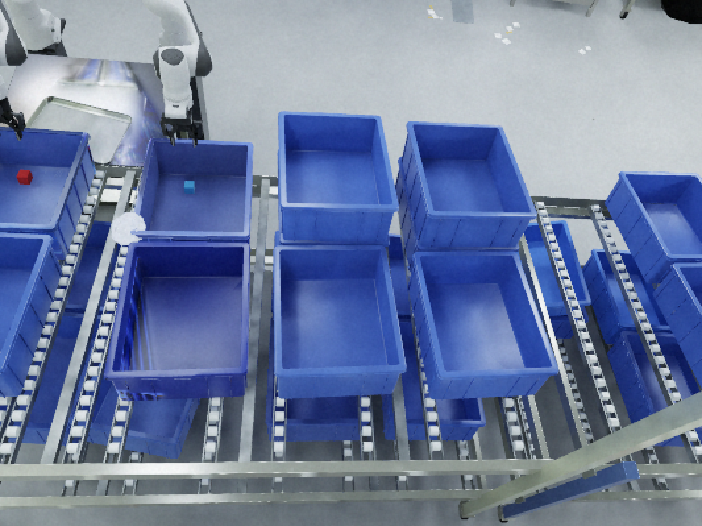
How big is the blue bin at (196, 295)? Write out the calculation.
True span ≈ 48.5 cm
Opposite edges: (175, 399), (178, 241)
Span in pixels = √((178 - 175)² + (399 - 241)²) = 158 px
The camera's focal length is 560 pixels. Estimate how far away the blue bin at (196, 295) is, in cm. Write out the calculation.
Distance = focal length × true span / span in pixels = 560 × 48.5 / 158 = 171.9 cm
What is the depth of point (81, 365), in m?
1.668
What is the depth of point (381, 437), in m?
2.516
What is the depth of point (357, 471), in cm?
157.4
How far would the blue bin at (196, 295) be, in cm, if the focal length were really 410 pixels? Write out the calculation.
Distance = focal length × true span / span in pixels = 410 × 48.5 / 158 = 125.9 cm
